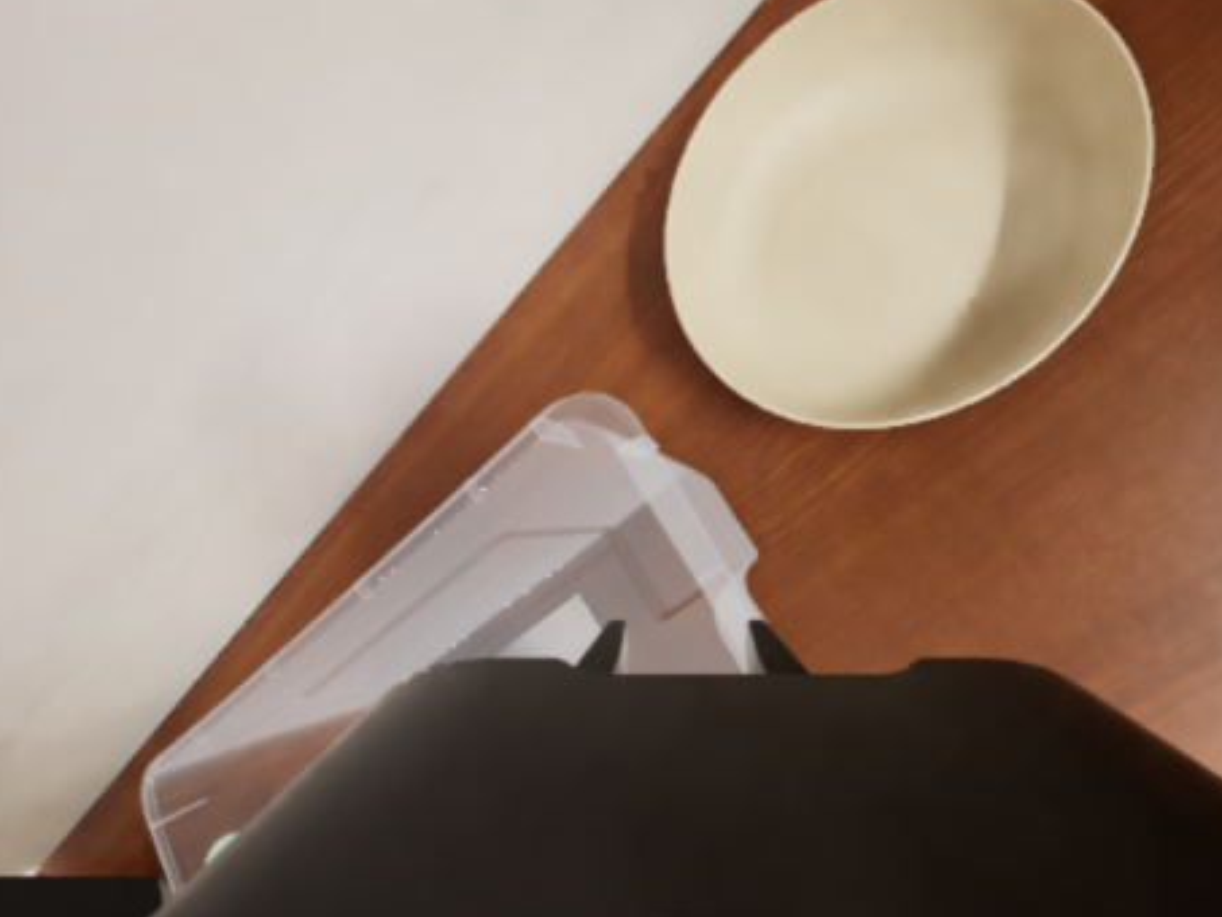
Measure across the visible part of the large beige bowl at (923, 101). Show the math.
True size ≈ 20.2 cm
Edge pixels: (759, 46), (1058, 344)
Apparent size = sqrt((1058 - 759)^2 + (344 - 46)^2) = 422 px
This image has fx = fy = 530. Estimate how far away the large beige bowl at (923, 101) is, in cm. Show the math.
Depth = focal length * true size / apparent size = 530 * 20.2 / 422 = 25.4 cm
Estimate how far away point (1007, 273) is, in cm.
25.8
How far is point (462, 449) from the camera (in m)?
0.40
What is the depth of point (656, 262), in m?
0.33
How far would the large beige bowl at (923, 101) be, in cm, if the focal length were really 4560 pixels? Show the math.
Depth = focal length * true size / apparent size = 4560 * 20.2 / 422 = 218.3 cm
